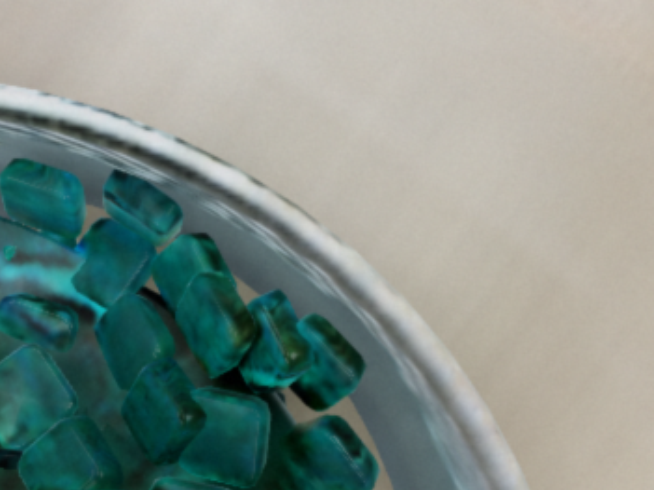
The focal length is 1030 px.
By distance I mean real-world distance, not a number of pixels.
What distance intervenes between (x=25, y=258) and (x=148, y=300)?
0.03 meters

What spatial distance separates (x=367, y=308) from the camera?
172 mm

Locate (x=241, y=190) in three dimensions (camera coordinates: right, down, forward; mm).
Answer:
(-14, -9, 168)

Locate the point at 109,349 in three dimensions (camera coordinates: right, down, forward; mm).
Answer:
(-42, 20, 197)

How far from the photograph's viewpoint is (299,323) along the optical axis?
7.37 inches

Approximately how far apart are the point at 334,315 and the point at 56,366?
0.06m

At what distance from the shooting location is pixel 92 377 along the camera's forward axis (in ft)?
0.64

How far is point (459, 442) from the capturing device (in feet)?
0.60

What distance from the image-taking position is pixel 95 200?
8.62 inches

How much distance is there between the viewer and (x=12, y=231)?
0.20 m

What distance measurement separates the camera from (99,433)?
0.18 meters

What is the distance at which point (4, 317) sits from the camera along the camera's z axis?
0.20m

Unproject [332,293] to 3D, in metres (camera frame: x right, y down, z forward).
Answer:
(0.001, 0.009, 0.187)

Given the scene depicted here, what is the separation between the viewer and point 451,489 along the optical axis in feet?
0.67

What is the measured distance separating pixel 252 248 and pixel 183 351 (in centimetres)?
2.6
